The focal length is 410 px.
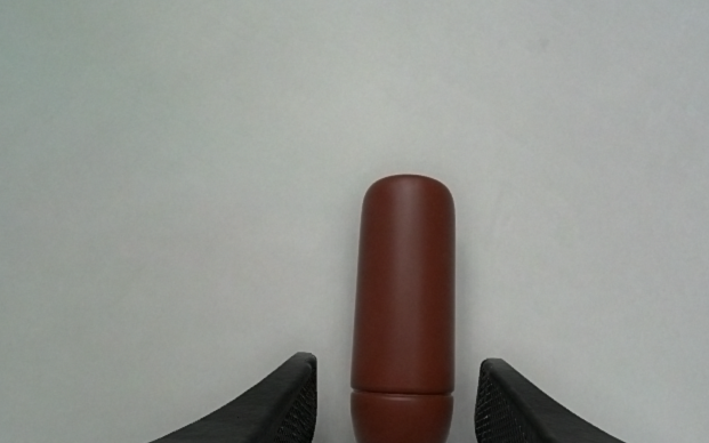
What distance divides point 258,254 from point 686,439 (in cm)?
15.8

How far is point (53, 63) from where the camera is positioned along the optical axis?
0.19 m

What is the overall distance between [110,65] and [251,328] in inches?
4.97

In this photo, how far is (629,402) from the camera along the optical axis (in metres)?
0.12

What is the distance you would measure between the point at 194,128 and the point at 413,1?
0.11 m

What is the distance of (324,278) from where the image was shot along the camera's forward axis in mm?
146

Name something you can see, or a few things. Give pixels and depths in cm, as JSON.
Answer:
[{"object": "reddish-brown pestle", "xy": [411, 353], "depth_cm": 10.5}]

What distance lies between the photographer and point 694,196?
144 millimetres

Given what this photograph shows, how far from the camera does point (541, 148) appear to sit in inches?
6.17

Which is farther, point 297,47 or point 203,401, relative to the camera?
point 297,47

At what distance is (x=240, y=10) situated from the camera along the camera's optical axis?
0.629 ft

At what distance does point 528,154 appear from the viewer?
0.16m

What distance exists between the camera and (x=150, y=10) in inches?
7.68

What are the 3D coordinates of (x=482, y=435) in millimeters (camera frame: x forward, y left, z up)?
(102, -35, -58)

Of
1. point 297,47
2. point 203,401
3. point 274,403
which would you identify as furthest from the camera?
point 297,47

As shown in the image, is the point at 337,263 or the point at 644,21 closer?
the point at 337,263

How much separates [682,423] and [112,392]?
0.616ft

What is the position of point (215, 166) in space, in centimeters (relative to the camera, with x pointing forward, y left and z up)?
(16.6, 5.2, 2.0)
